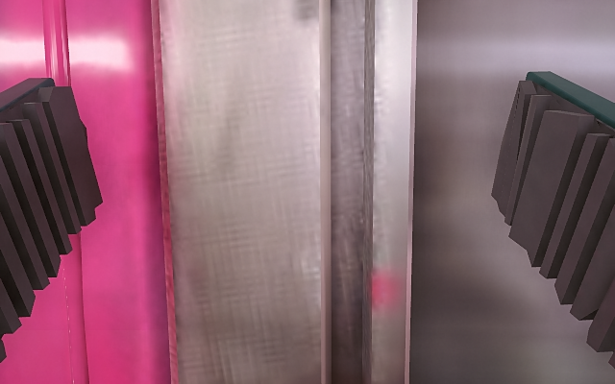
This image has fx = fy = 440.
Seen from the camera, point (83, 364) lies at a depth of 4.1 inches.
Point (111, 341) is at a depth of 4.1 inches.
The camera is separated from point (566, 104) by 2.5 inches.
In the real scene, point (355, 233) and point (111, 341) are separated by 2.6 inches, point to point.
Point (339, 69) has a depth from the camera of 3.1 inches.
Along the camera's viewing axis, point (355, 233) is 3.3 inches out.
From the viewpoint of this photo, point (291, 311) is 3.1 inches away.
